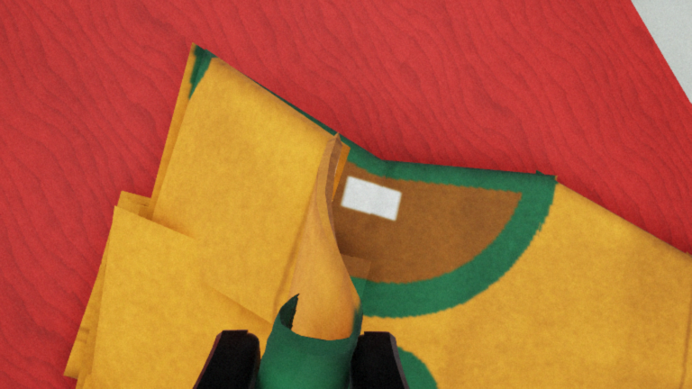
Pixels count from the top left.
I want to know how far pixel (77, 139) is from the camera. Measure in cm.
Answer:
approx. 30.6 centimetres
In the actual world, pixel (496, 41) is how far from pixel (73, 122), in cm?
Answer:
approx. 18.7 centimetres
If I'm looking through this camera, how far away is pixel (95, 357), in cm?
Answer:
approx. 27.2 centimetres
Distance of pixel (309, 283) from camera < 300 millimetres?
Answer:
yes
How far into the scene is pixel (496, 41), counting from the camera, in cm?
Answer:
approx. 34.1 centimetres
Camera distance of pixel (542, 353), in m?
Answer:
approx. 0.323 metres
